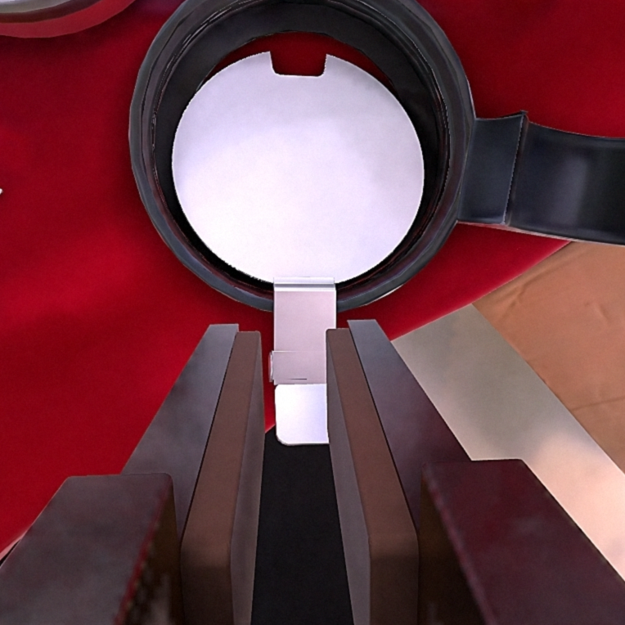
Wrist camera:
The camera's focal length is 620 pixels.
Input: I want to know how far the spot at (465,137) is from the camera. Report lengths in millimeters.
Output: Roughly 134 millimeters.
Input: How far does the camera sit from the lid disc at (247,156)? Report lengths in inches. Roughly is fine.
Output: Roughly 5 inches.
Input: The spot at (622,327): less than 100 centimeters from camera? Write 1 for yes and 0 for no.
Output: 1
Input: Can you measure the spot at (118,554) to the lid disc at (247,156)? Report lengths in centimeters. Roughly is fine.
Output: They're about 12 centimeters apart.
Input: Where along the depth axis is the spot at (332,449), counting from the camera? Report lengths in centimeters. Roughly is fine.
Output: Close to 7 centimeters.
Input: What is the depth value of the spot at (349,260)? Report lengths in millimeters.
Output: It's about 136 millimeters away.
